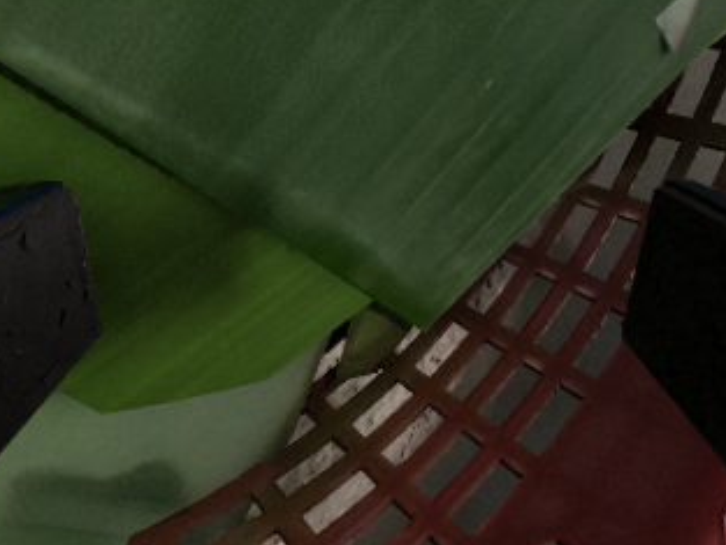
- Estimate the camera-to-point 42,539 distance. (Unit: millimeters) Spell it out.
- One hundred twenty-three millimetres
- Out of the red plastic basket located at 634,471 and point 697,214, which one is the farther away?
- The red plastic basket located at 634,471
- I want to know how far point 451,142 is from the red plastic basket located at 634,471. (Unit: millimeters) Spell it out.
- One hundred three millimetres
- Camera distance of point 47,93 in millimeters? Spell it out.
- Eighty-two millimetres
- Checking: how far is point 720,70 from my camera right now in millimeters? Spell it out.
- Two hundred four millimetres
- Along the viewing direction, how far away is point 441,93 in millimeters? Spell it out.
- One hundred thirty millimetres
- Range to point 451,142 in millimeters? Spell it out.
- One hundred forty-three millimetres
